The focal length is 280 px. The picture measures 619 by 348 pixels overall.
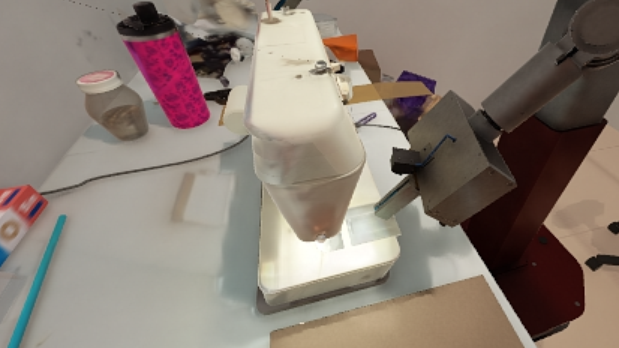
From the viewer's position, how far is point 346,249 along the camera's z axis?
37.6cm

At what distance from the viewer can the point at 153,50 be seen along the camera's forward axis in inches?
25.28

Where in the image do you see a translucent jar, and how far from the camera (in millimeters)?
(125, 107), 696 millimeters

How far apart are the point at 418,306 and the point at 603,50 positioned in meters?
0.35

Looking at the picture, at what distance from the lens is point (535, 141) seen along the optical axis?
0.49 meters

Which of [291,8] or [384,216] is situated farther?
[291,8]

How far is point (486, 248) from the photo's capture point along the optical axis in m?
0.76

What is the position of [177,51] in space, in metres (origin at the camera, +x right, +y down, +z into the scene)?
(-0.265, -0.264, 0.668)

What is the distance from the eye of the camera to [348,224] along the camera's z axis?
0.40 m

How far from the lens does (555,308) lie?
690mm

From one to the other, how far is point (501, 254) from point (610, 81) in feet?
1.74

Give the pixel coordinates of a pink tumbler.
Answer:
[171,75]

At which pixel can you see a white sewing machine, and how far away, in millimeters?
[309, 237], 315 millimeters

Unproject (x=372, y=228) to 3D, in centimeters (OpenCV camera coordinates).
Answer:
(9.2, 7.5, 39.1)

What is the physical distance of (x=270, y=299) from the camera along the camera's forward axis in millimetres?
388

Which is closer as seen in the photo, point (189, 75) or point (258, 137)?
point (258, 137)

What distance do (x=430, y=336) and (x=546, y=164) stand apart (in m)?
0.43

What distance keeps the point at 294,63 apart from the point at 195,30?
1.09 m

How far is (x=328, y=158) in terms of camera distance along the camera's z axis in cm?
24.8

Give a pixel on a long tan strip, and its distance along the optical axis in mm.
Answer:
(412, 90), 790 mm

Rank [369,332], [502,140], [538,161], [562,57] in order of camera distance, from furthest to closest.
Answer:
[502,140]
[538,161]
[369,332]
[562,57]
